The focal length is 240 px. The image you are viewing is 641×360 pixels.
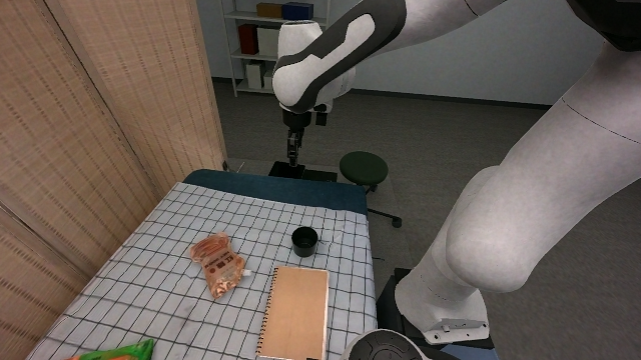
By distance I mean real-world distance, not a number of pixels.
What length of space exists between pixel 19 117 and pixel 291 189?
2.418 feet

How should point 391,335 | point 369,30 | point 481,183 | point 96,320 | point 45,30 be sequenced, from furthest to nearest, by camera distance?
1. point 45,30
2. point 96,320
3. point 481,183
4. point 369,30
5. point 391,335

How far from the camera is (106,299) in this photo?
22.73 inches

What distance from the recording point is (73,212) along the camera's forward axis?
28.56 inches

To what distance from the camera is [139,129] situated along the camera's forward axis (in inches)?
39.55

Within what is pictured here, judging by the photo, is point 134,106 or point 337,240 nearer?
point 337,240

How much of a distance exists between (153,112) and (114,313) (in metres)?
0.815

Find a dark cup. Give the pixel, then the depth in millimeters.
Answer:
[305, 240], 732 millimeters

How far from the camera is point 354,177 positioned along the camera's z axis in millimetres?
1431

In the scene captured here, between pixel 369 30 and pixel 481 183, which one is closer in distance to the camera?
pixel 369 30

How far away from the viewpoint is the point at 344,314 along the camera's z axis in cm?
58.9

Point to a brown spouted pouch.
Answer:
(212,251)

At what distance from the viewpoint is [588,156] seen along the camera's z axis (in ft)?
0.809

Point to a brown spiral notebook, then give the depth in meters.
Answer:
(303, 333), 0.544 meters

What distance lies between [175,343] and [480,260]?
2.039ft

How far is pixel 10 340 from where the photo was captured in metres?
0.556

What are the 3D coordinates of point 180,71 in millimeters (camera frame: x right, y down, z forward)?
(-646, -502, 1098)

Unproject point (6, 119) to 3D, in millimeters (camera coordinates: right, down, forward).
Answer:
(-736, -142, 556)

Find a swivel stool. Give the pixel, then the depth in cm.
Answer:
[350,164], 151.0 cm

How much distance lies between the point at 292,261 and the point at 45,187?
70.5 cm

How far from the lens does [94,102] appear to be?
32.33 inches
